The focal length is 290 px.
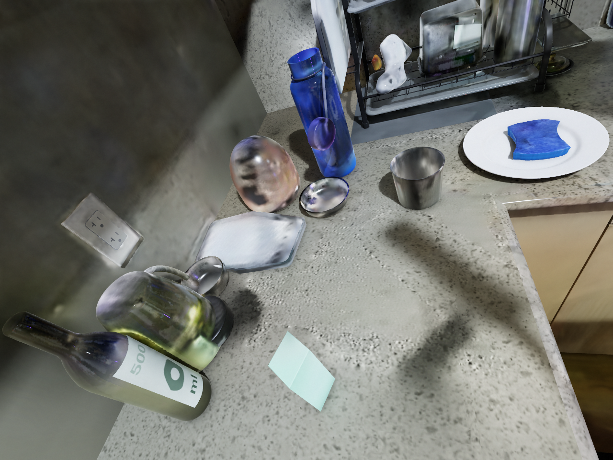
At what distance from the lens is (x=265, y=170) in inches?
24.55

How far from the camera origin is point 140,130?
0.58 metres

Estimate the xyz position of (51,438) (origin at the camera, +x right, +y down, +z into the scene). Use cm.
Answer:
(-35.1, 28.7, 40.3)

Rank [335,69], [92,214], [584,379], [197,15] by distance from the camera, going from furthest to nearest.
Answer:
[584,379] → [197,15] → [335,69] → [92,214]

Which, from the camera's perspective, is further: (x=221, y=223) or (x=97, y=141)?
(x=221, y=223)

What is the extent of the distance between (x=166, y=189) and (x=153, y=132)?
0.12m

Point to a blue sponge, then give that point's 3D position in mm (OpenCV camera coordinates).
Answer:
[537,136], at (434, -175, 551)

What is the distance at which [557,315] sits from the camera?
30.95 inches

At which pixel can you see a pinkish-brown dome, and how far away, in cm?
(277, 186), 64.8 cm

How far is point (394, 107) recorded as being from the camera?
2.451ft

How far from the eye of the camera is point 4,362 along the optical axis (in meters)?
0.37

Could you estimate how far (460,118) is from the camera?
0.70 metres

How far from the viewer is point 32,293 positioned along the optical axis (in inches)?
15.74

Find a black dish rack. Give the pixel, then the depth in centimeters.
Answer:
[463,83], 73.5 centimeters

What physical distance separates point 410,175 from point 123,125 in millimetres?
564

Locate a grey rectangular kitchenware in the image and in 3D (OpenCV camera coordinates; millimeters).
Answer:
[448,27], at (323, -459, 666)

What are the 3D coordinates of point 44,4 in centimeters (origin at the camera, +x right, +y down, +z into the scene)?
(-39.9, -34.3, 44.7)

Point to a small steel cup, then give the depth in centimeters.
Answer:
(423,191), 52.0 centimeters

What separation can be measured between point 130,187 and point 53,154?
0.13 meters

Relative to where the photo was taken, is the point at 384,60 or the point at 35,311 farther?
the point at 384,60

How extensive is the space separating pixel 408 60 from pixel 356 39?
171 mm

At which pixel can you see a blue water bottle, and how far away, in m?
[334, 154], 0.653 m

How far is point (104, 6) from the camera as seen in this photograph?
0.54 m
